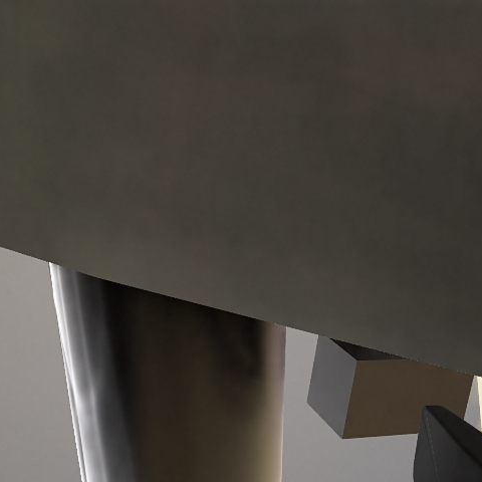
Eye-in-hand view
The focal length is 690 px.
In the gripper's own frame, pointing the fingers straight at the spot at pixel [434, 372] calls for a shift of 6.3 centimeters right and 4.5 centimeters down.
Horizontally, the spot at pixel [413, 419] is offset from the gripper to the right.
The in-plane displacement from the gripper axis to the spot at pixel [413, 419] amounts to 5.8 centimeters right and 5.9 centimeters down.
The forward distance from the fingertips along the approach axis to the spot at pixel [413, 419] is 7.7 centimeters.
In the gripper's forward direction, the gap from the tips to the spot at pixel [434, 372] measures 8.1 centimeters.
